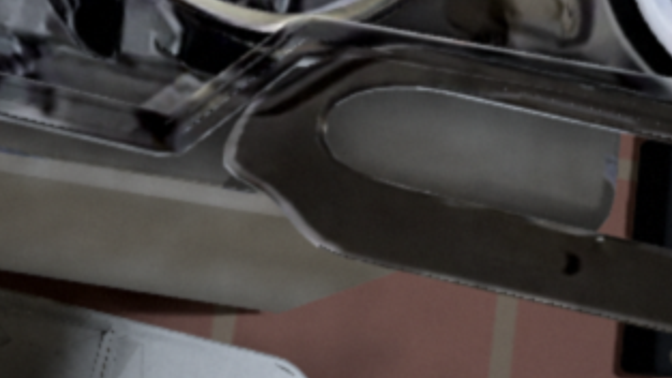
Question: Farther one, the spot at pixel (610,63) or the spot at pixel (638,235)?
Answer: spot at pixel (638,235)

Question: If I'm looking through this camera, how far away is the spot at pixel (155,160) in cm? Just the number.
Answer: 42.1

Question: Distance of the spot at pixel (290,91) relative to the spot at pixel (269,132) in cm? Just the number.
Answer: 1.5

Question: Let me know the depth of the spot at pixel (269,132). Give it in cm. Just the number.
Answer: 39.0

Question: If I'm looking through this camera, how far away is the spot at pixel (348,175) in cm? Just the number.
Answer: 39.2

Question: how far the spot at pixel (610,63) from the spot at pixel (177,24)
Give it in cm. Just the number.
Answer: 14.7

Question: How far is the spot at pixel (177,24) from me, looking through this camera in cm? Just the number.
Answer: 41.0

